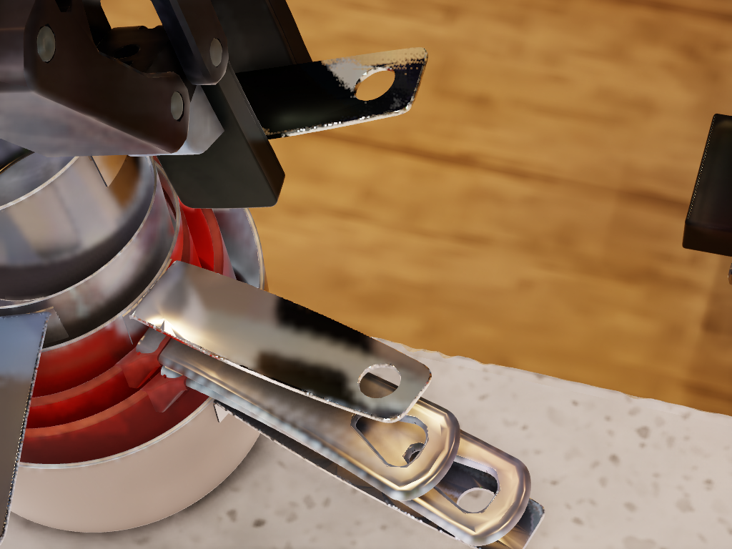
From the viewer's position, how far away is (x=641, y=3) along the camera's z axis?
1.730m

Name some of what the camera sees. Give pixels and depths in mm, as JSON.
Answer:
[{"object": "measuring cup", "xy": [174, 298], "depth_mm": 559}]

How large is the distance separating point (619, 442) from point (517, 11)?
1.169m

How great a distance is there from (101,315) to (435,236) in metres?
1.115

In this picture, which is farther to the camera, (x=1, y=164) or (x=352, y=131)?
(x=352, y=131)

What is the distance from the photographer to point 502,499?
53.5 centimetres

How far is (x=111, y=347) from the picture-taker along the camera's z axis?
0.566m

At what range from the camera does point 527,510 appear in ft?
1.786

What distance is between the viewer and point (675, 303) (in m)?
1.627

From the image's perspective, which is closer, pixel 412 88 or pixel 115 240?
pixel 412 88

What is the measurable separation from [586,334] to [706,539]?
1.051m

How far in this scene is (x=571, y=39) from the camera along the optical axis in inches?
67.91

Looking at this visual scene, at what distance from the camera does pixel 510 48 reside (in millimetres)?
1729

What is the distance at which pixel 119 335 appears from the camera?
56.5 centimetres

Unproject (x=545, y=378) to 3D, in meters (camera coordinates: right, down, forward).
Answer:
(0.039, 0.023, 0.600)

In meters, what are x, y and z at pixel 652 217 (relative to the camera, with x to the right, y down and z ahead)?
(0.173, -0.034, 1.657)

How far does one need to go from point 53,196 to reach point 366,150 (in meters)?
1.172
